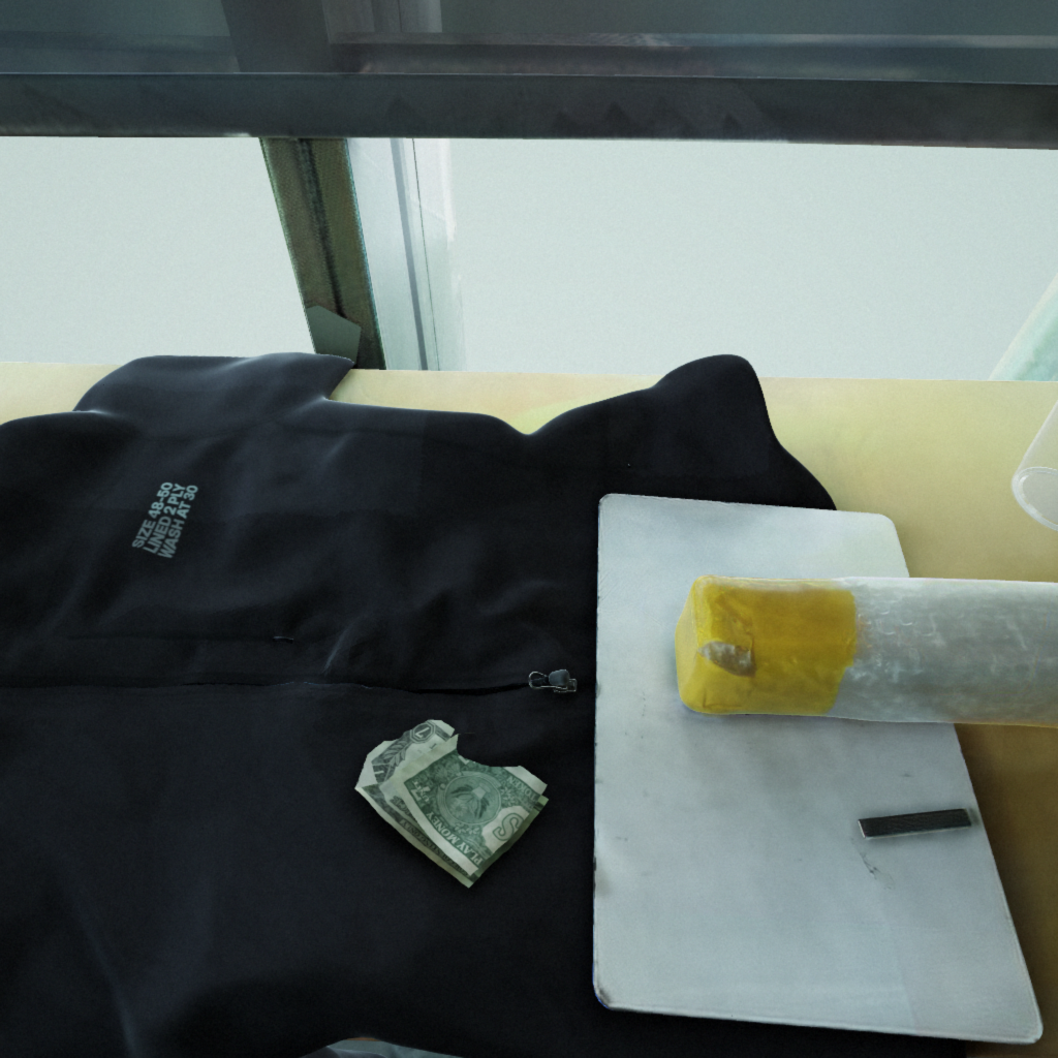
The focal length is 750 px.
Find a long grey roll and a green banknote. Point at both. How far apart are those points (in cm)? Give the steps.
Long grey roll: at (950, 665), depth: about 37.3 cm
Green banknote: at (441, 805), depth: about 37.6 cm
Gap across the image: about 26.3 cm
Depth gap = 37.6 - 37.3 = 0.3 cm
Distance = sqrt(gap across the image^2 + depth gap^2) = sqrt(26.3^2 + 0.3^2) = 26.3 cm
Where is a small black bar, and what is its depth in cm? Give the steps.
Pixel: (918, 826)
Edge pixels: (859, 829), (970, 817)
Span in pixels = sqrt((970 - 859)^2 + (829 - 817)^2) = 112 px
Actual span: about 5.9 cm
Distance from the camera = focal length * actual span / span in pixels = 750 * 5.9 / 112 = 39.5 cm
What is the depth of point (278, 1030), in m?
0.323
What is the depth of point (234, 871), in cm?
35.9
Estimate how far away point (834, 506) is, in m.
0.515
